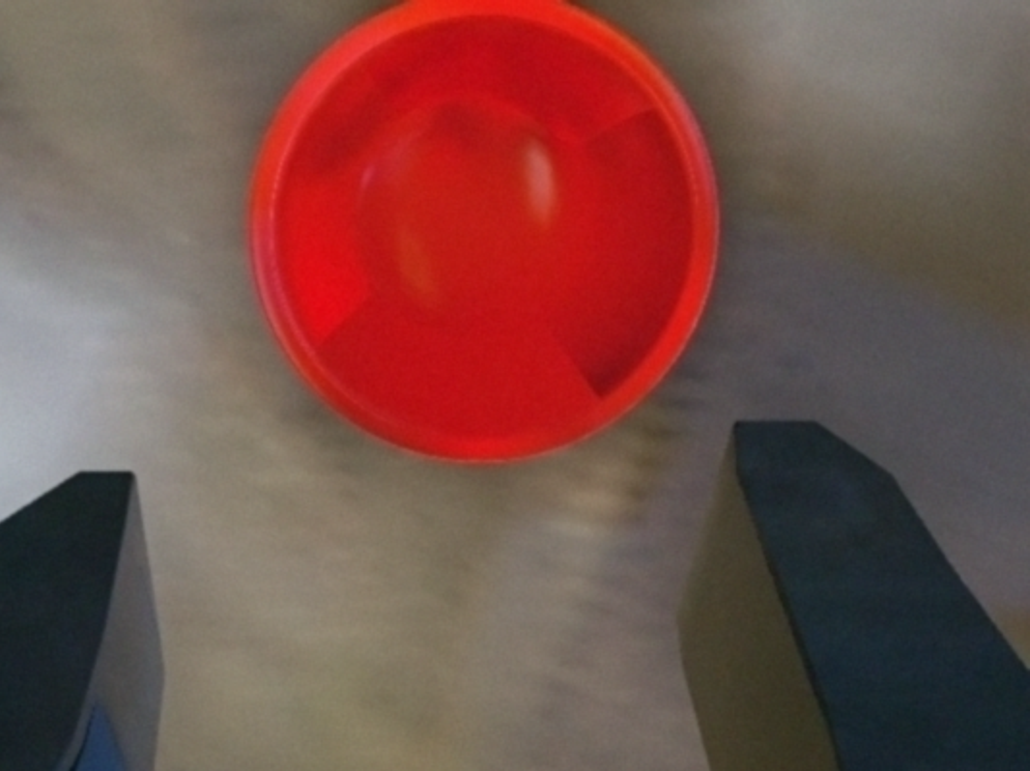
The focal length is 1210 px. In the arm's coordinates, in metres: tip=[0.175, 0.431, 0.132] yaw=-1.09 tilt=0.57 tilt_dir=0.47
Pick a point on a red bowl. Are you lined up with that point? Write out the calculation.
Red bowl: pixel (545, 290)
Where the gripper would land: (423, 424)
Gap right in the image ~ 0.015 m
Gap up in the image ~ 0.018 m
Image right, in the arm's axes = (cos(yaw), sin(yaw)) = (cos(-1.09), sin(-1.09)) = (0.462, -0.887)
Image up, in the arm's axes = (-sin(yaw), cos(yaw)) = (0.887, 0.462)
Move = gap right * image right + gap up * image up = 0.015 * (0.462, -0.887) + 0.018 * (0.887, 0.462) = (0.023, -0.005) m
Goal = tip + move = (0.175, 0.431) + (0.023, -0.005) = (0.198, 0.426) m
Distance to move = sqrt(0.023**2 + (-0.005)**2) = 0.024 m
Lined up (within 0.02 m)? 0.024 >= 0.02, so no
